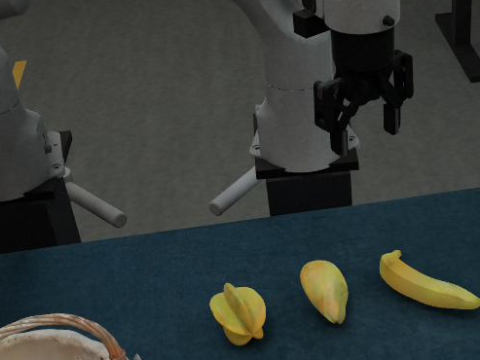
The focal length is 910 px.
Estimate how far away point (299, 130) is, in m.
1.459
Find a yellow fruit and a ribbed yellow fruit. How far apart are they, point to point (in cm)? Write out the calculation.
Yellow fruit: pixel (329, 281), depth: about 118.8 cm
Ribbed yellow fruit: pixel (239, 307), depth: about 115.3 cm
Offset in the image plane: about 11.9 cm
Depth offset = 118.8 - 115.3 = 3.5 cm
Distance = sqrt(offset in the image plane^2 + depth offset^2) = sqrt(11.9^2 + 3.5^2) = 12.4 cm
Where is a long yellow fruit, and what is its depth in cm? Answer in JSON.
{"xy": [397, 280], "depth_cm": 122.4}
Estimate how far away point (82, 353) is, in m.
1.035
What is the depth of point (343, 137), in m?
1.123
